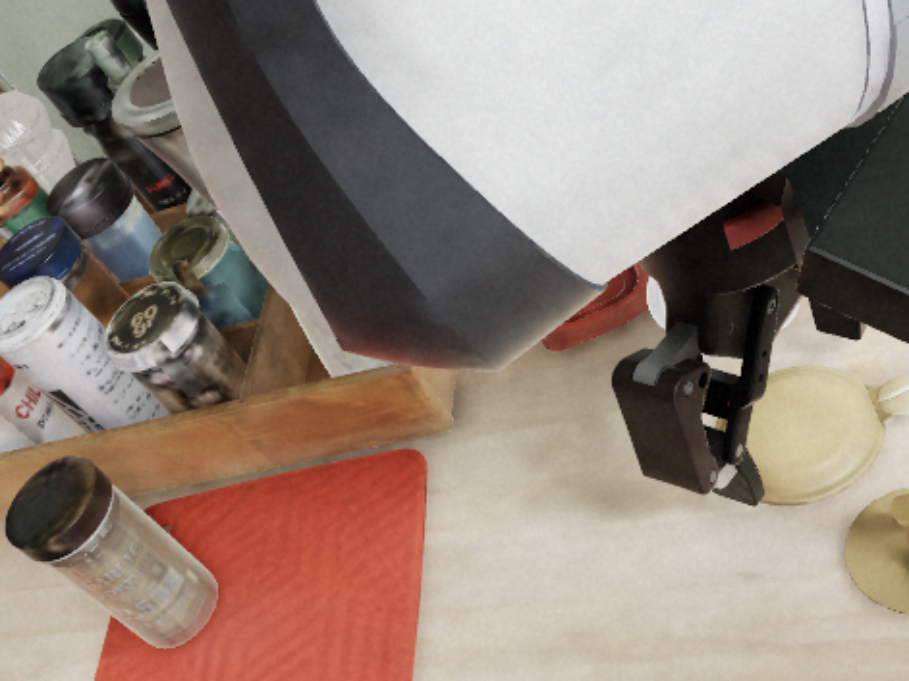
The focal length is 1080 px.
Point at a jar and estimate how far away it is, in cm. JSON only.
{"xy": [178, 608], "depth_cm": 53.9}
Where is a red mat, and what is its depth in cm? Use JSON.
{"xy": [294, 599], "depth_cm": 54.2}
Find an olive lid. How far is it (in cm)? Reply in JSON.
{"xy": [904, 544], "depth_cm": 43.1}
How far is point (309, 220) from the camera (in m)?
0.172
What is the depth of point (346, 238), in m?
0.172
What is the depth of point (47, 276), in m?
0.578
